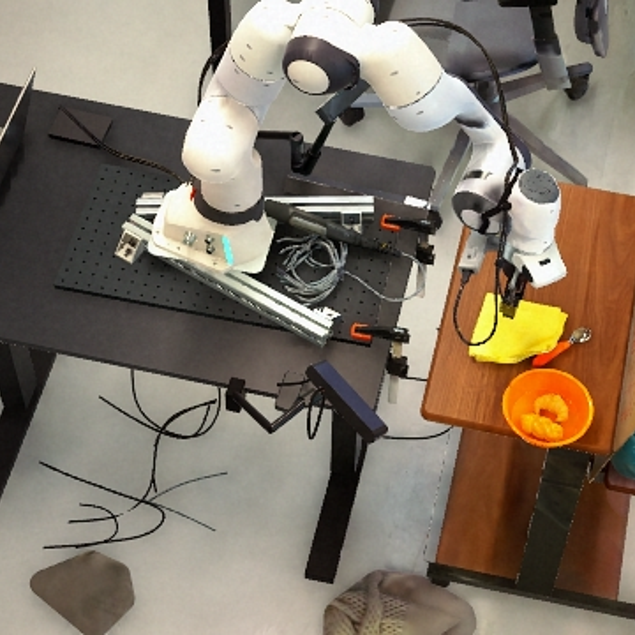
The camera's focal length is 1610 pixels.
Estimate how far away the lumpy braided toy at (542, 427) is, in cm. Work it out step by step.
Actual size ≈ 8.0 cm
Edge pixels: (520, 419), (562, 435)
Size in the image = sqrt((562 - 520)^2 + (435 - 419)^2) = 45 px
Distance from the camera = focal length * actual size / size in the image = 1610 * 8.0 / 45 = 286.2 cm
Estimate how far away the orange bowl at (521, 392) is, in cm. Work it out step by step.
Actual size ≈ 16.0 cm
Edge pixels: (502, 408), (592, 408)
Size in the image = 592 - 502 = 90 px
Distance from the camera = focal length * actual size / size in the image = 1610 * 16.0 / 90 = 286.2 cm
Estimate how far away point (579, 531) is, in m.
3.563
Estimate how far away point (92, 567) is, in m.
3.488
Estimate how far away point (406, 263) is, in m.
3.124
